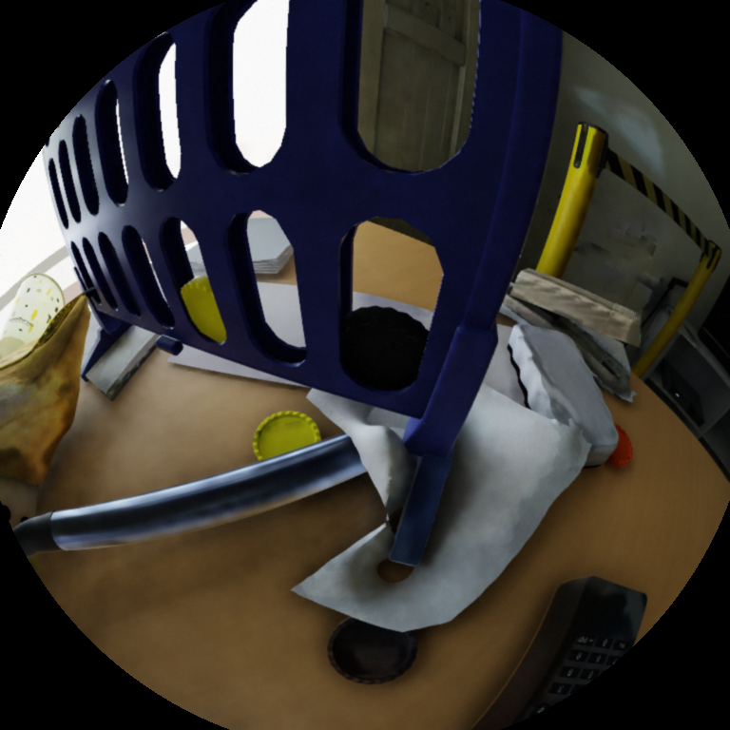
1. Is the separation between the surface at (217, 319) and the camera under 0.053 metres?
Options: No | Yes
No
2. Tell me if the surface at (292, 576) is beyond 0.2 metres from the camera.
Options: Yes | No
No
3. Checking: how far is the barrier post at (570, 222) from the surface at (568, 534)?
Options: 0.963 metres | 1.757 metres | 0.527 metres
0.527 metres
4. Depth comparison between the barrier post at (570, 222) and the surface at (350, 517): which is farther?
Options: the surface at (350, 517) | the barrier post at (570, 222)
the barrier post at (570, 222)
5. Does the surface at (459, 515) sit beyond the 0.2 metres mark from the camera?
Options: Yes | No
No
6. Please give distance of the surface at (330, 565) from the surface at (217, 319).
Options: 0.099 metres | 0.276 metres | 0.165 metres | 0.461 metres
0.099 metres
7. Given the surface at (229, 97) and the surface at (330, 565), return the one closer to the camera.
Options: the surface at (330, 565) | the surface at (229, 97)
the surface at (229, 97)
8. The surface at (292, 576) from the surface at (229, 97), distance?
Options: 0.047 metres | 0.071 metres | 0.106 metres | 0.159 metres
0.159 metres
